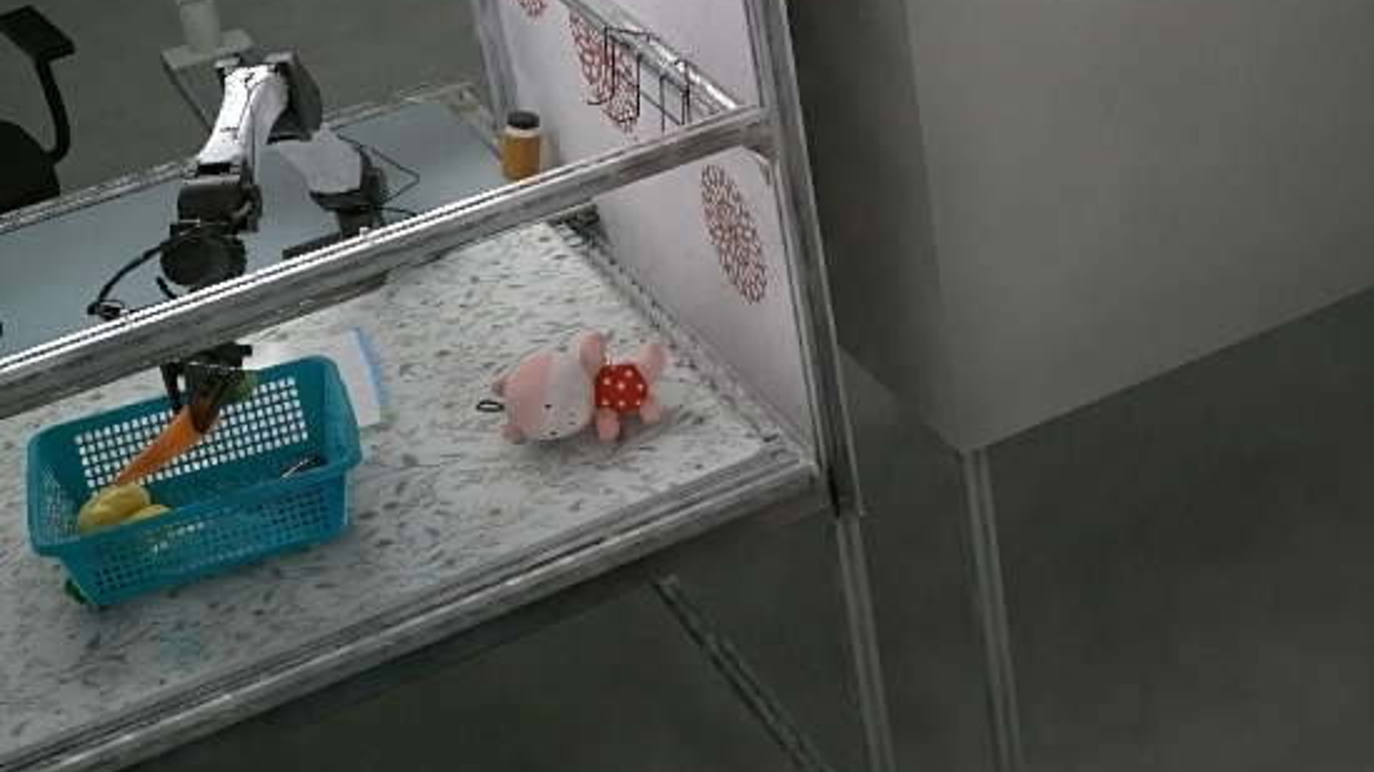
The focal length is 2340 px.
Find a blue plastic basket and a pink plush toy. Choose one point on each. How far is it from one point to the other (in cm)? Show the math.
Blue plastic basket: pixel (53, 453), depth ≈ 265.6 cm
Pink plush toy: pixel (558, 381), depth ≈ 266.0 cm
Difference in the image plane ≈ 57.8 cm
Depth difference = 266.0 - 265.6 = 0.4 cm
Straight-line distance = √(difference in the image plane² + depth difference²) = √(57.8² + 0.4²) = 57.8 cm
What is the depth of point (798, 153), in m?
2.455
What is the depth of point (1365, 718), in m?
3.202
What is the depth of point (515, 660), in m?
3.565
